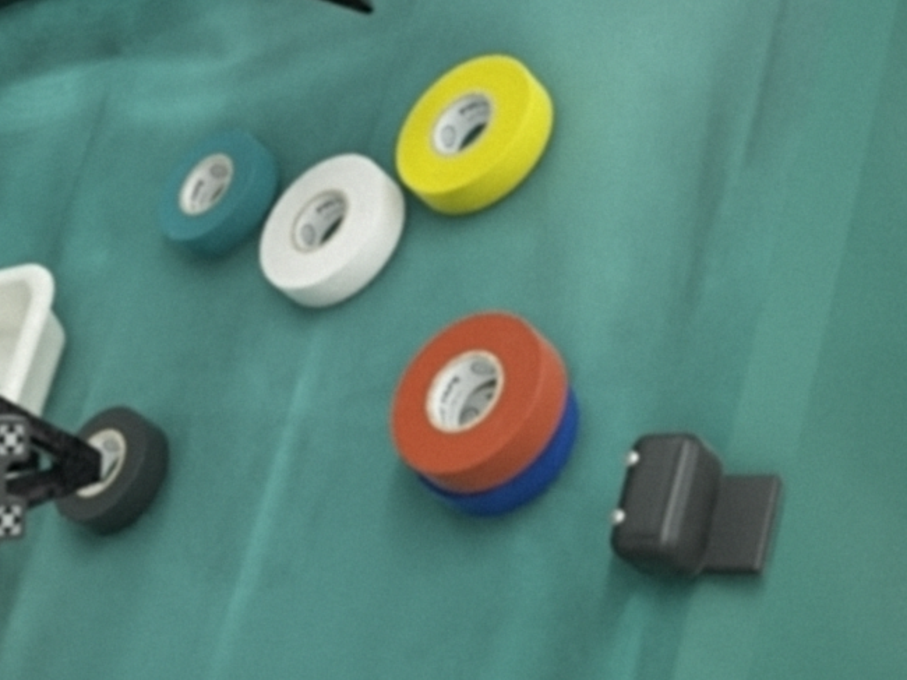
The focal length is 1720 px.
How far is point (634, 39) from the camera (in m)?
0.798
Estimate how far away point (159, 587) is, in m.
0.846
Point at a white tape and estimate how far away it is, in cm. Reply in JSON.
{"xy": [300, 204], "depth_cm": 87.3}
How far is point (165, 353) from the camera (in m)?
0.928
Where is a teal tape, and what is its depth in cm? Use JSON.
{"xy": [228, 219], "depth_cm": 91.2}
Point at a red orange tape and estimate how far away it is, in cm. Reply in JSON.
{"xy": [497, 353], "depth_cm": 70.7}
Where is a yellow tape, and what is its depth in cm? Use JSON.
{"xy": [507, 131], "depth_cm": 79.5}
